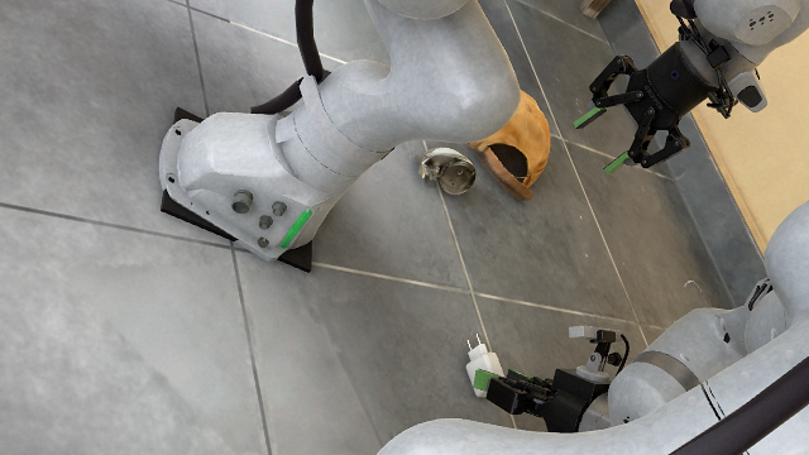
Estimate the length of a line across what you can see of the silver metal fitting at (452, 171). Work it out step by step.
Real size ≈ 10.0 cm
Edges: (419, 152), (472, 183)
Size in the image = √((472 - 419)² + (183 - 152)²) = 61 px
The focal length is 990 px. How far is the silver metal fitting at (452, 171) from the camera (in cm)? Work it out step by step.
Depth = focal length · real size / size in the image = 990 · 10.0 / 61 = 162.3 cm
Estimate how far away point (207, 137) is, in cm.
115.9
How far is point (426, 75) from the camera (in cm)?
100.3
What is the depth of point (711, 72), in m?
1.123
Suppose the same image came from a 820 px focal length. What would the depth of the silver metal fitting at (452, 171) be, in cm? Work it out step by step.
Depth = focal length · real size / size in the image = 820 · 10.0 / 61 = 134.4 cm
